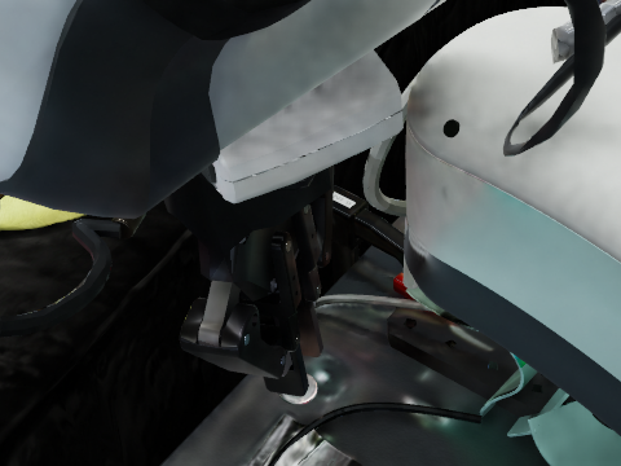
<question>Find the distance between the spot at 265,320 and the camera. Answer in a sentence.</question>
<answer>That's 55.7 cm.</answer>
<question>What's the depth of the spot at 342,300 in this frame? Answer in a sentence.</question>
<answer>I'd say 49.2 cm.</answer>
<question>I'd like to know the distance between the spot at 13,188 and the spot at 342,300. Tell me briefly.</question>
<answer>Approximately 33.3 cm.</answer>
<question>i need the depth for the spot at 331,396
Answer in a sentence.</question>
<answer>It's 46.9 cm away.</answer>
